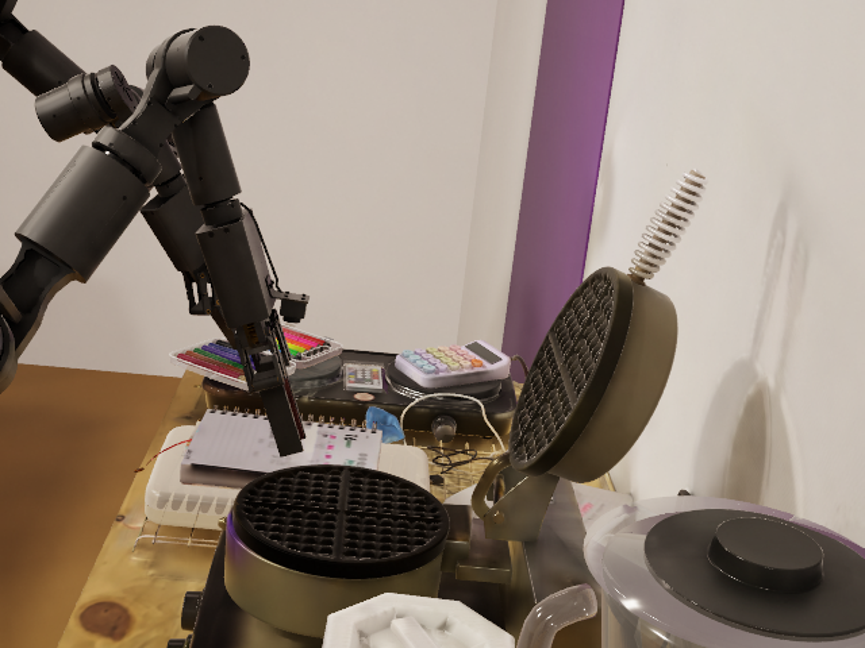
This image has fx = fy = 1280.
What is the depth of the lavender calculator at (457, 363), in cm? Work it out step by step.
Physical size: about 15.6 cm
Opposite edges: (401, 371), (509, 357)
Apparent size = sqrt((509 - 401)^2 + (371 - 357)^2) = 109 px
Distance from the camera = focal length * physical size / apparent size = 1280 * 15.6 / 109 = 183.2 cm
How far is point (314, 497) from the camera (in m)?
1.118
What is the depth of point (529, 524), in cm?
107.5
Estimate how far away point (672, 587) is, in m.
0.638
